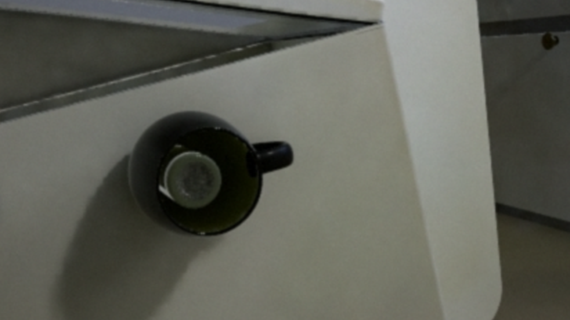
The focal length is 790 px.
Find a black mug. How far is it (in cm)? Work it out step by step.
Pixel: (227, 148)
Endpoints: (132, 151), (258, 198)
Size in the image = √((258 - 132)² + (198 - 151)²) = 134 px
True size ≈ 11.1 cm
Depth = focal length · true size / size in the image = 790 · 11.1 / 134 = 65.4 cm
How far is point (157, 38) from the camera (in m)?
1.018
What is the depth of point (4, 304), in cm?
69.0
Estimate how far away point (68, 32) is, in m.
0.990
